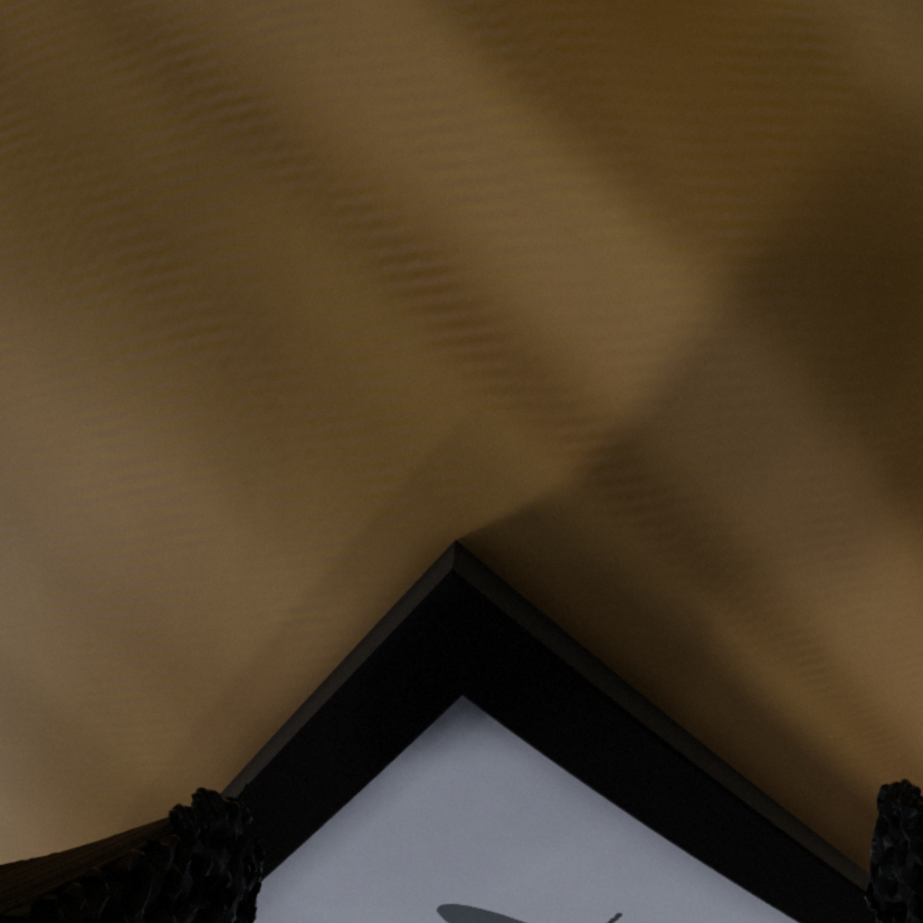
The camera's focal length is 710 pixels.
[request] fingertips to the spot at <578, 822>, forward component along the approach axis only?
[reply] Around 25 millimeters
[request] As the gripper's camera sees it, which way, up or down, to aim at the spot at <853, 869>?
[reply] Down
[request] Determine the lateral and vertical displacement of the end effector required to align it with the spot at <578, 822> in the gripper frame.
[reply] Right 3 millimeters and down 14 millimeters
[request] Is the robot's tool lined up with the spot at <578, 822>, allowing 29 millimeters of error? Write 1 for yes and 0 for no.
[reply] 1
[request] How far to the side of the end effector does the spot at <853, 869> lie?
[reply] Right 68 millimeters
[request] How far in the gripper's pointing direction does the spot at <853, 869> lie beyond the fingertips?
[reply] Around 35 millimeters
